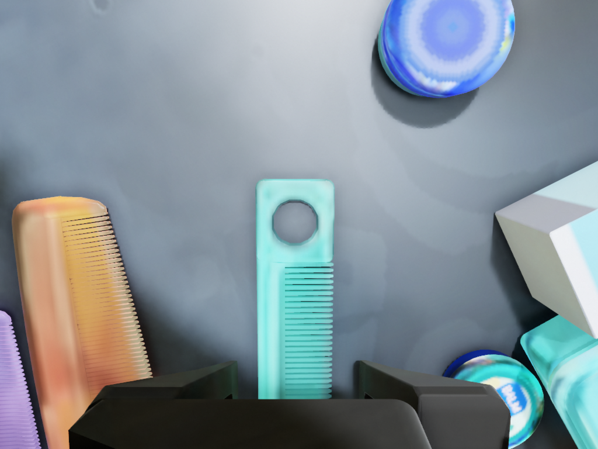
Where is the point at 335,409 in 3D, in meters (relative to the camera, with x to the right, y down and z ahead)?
(0.008, 0.038, 0.102)

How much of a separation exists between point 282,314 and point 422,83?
3.73 inches

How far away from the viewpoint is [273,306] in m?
0.183

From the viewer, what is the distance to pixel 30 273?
6.95 inches

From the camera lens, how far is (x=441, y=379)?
12.1 cm

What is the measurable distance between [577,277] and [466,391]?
6.2 cm

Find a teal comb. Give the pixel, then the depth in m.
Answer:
(276, 351), 0.186 m

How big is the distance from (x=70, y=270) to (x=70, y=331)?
0.076ft

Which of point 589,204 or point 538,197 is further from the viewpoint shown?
point 538,197

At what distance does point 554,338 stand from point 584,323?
0.080 ft

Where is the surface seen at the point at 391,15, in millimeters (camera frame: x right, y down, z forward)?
(27, -62, 146)

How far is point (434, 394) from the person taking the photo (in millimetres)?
106

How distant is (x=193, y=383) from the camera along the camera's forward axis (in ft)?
0.387

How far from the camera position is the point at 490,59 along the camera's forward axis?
5.83 inches

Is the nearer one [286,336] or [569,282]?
[569,282]

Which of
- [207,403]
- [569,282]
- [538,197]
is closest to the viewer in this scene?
[207,403]

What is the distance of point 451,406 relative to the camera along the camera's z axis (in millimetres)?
106

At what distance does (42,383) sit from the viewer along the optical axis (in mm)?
184

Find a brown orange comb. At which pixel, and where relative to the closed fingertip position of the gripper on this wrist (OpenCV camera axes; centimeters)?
(69, 362), offset (-8.5, -0.6, 0.0)
